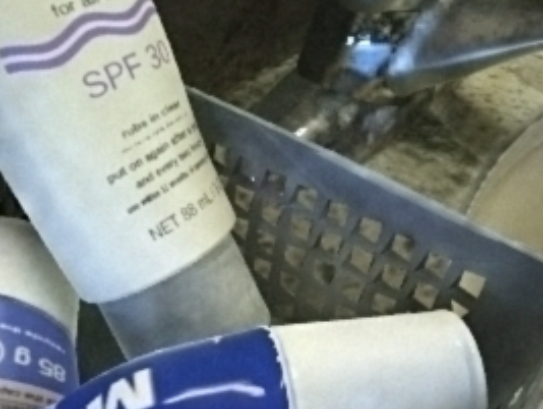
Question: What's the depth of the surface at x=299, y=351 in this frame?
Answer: approximately 4.2 inches

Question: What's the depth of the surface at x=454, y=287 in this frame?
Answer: approximately 5.3 inches

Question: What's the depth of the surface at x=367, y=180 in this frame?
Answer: approximately 5.4 inches

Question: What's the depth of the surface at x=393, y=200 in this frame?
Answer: approximately 5.3 inches

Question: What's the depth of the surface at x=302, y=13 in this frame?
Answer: approximately 11.3 inches

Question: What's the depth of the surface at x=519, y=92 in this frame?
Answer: approximately 11.2 inches

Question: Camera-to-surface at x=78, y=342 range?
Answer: approximately 6.7 inches

